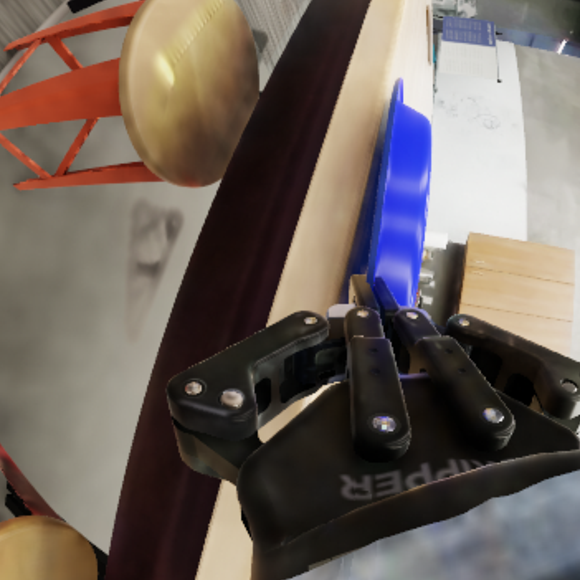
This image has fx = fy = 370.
Query: whether the blue plate at (404, 261) is farther from the viewer than the stool at (50, 564)
Answer yes or no.
Result: No
Query: Any idea how far the stool at (50, 564) is from point (37, 225)?
Result: About 35.6 inches, straight-line.
Query: Depth to point (511, 387), please.
Result: Point (511, 387) sits about 4.4 inches away.
Query: Okay, how far behind point (410, 147) does point (134, 296) sit?
Result: Just about 48.1 inches.
Query: Let me know the depth of point (171, 298).
Result: 63.5 inches or so.
Query: Work out how much farther point (37, 225) lies from the camera than point (298, 379) does.
Result: Close to 31.2 inches.
